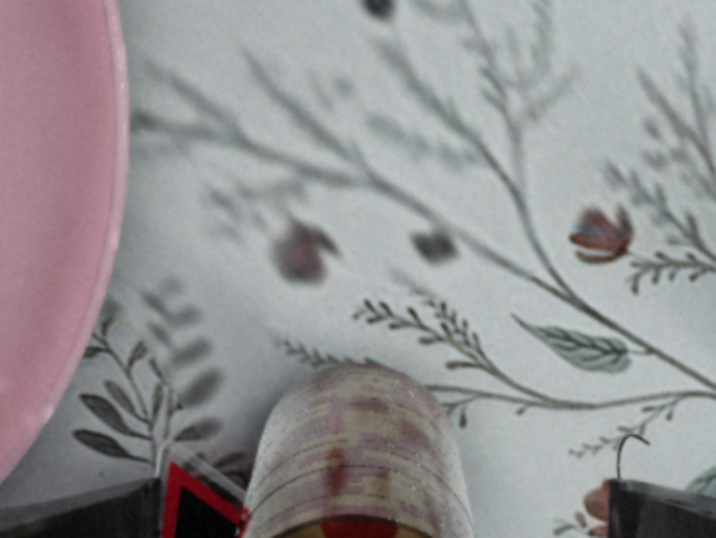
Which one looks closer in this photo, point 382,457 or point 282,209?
point 382,457

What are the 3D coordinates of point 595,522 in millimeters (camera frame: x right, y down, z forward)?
(48, 52, 223)

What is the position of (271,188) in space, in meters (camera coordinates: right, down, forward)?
(-0.016, -0.015, 0.209)

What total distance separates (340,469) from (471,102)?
7.7 cm

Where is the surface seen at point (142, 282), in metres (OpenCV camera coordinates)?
(-0.042, 0.003, 0.213)

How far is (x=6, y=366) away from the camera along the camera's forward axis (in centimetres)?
20.3

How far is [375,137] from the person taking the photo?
0.206 m

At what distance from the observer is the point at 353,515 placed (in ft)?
0.491

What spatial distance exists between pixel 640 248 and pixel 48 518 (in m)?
0.128

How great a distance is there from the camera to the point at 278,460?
17.9cm

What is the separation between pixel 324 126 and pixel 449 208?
28 mm

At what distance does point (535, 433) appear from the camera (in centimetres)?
21.9

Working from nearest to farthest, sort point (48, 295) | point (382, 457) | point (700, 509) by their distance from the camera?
1. point (700, 509)
2. point (382, 457)
3. point (48, 295)

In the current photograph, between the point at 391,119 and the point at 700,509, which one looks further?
the point at 391,119

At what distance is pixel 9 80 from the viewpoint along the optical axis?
200 mm

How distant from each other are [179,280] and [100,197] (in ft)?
0.104

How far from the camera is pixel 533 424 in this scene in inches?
8.60

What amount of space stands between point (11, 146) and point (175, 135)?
30mm

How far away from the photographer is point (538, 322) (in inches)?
8.42

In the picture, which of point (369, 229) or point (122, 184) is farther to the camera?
point (369, 229)

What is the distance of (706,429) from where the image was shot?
218mm

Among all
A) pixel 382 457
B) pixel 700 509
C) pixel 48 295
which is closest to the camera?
pixel 700 509
